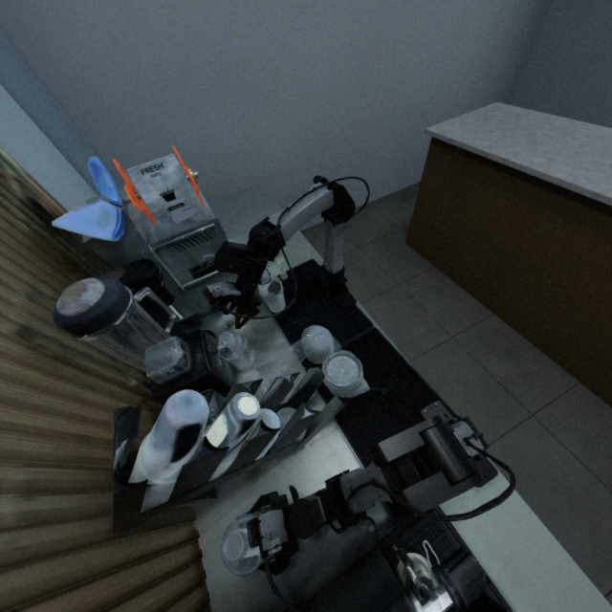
Given the black cup rack near (129, 496) and the blue cone near (105, 220), return the one farther from the camera.
A. the blue cone
B. the black cup rack
A. the blue cone

Which is the more faraway one, point (601, 586) or point (536, 313)?
A. point (536, 313)
B. point (601, 586)
A. point (536, 313)

the camera and point (208, 31) more than 2 feet apart?
A. No
B. Yes
B. Yes

Point (183, 32) is how far from the camera?
A. 4.6 feet
B. 7.7 feet
C. 2.7 feet
A. 4.6 feet

Work out how far the blue cone near (105, 220) is from point (499, 155).
A. 15.1 feet
B. 9.5 feet
C. 6.0 feet
D. 3.8 feet
C. 6.0 feet

What's the distance from my viewpoint to point (288, 177)?
A. 7.4 feet
B. 3.8 feet
C. 2.7 feet
D. 5.3 feet
A. 7.4 feet

